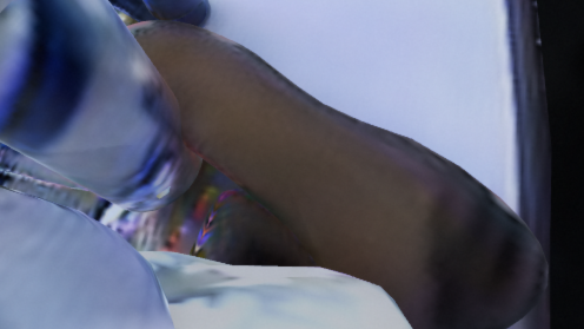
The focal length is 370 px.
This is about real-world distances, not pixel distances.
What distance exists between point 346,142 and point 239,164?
4.6 cm

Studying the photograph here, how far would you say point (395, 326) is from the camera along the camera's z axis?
65mm

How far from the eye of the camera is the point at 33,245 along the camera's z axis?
71mm

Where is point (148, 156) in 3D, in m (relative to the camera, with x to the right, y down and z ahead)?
(-0.066, -0.004, 0.153)

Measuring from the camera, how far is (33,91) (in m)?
0.10

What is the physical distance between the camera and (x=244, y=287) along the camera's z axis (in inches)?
2.85

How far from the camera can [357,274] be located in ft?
0.46

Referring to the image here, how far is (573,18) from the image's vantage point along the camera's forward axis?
1.692ft

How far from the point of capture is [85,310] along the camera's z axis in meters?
0.06

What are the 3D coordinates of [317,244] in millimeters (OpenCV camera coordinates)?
(6, 30, 145)

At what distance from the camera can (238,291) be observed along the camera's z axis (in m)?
0.07

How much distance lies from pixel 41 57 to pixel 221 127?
0.08 m

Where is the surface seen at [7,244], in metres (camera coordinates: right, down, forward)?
(-0.063, 0.017, 0.072)

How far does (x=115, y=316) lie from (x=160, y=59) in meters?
0.17

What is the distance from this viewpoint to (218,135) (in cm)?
16.4

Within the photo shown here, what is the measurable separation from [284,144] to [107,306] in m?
0.10
